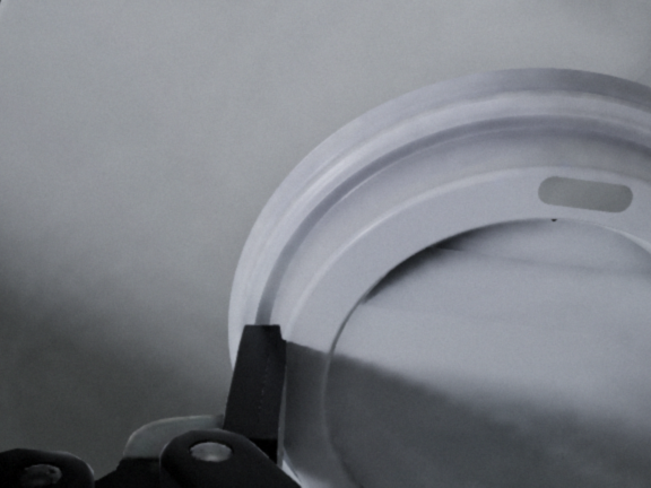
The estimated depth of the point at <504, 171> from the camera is 14.0 cm.
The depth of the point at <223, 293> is 25.7 cm.
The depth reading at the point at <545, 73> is 15.3 cm.
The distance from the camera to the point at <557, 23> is 22.6 cm.
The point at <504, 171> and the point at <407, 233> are 1.6 cm apart.
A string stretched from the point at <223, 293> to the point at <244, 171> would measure 3.3 cm.
